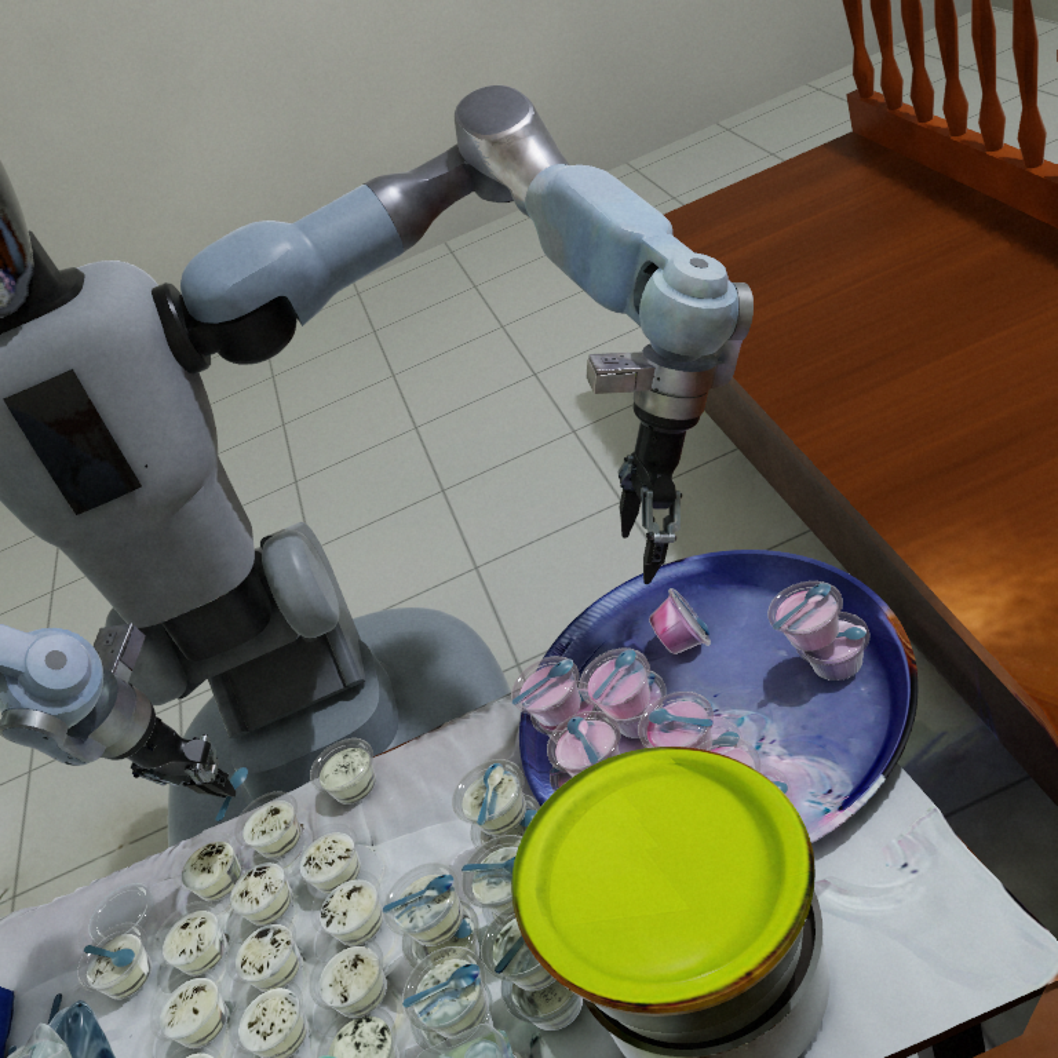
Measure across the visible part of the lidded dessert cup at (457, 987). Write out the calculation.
Physical size ≈ 8.0 cm
Endpoints: (405, 1012), (486, 974)
Size in the image = √((486 - 405)² + (1012 - 974)²) = 89 px
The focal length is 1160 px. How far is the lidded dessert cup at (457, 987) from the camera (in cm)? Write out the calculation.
Distance from the camera = focal length · physical size / size in the image = 1160 · 8.0 / 89 = 104.3 cm
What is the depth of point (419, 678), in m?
1.786
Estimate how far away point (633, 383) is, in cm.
114.9
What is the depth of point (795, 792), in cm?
118.2
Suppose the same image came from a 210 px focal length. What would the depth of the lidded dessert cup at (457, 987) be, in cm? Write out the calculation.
Distance from the camera = focal length · physical size / size in the image = 210 · 8.0 / 89 = 18.9 cm
